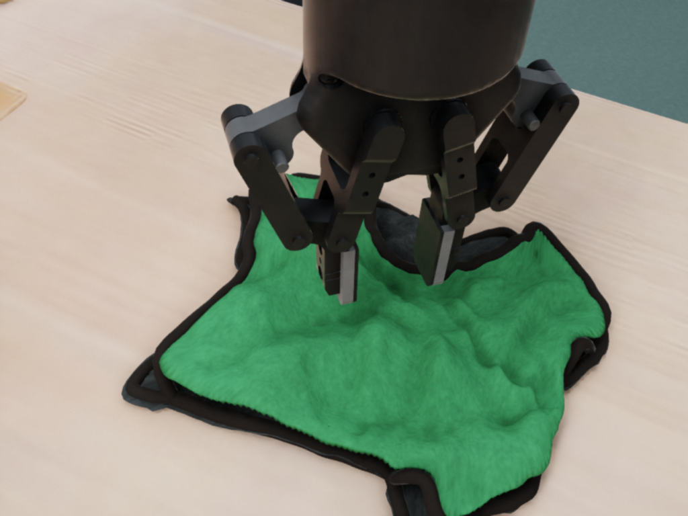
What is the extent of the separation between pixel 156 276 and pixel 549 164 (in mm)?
258

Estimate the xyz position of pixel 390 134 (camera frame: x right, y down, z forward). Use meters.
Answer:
(0.016, -0.043, 0.267)

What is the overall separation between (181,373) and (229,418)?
3.1cm

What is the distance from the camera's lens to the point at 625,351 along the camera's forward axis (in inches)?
15.88

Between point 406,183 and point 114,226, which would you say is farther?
point 406,183

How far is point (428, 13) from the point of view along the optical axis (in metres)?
0.217

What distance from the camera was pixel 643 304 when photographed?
1.396 ft

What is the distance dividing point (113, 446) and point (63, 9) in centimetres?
40.1

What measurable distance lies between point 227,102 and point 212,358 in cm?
23.4

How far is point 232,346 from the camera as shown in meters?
0.369

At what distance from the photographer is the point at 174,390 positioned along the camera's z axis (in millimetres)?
371

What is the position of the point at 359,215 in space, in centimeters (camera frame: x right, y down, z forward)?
(0.6, -1.7, 30.4)

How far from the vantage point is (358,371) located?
36.1 cm

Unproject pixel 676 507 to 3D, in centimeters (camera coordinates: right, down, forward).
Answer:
(14.8, 11.1, 34.6)

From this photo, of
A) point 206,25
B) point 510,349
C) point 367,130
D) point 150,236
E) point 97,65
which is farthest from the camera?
point 206,25

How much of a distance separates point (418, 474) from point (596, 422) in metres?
0.100

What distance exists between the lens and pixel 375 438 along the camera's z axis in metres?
0.343

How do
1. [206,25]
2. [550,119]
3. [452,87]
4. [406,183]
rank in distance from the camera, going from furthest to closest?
[206,25]
[406,183]
[550,119]
[452,87]

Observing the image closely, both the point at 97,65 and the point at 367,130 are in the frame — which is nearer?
the point at 367,130

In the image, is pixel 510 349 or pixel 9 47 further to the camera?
pixel 9 47

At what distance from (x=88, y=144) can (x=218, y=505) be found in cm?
27.0

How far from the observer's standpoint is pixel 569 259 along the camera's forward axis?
16.56 inches

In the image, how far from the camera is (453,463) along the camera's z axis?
1.095 ft
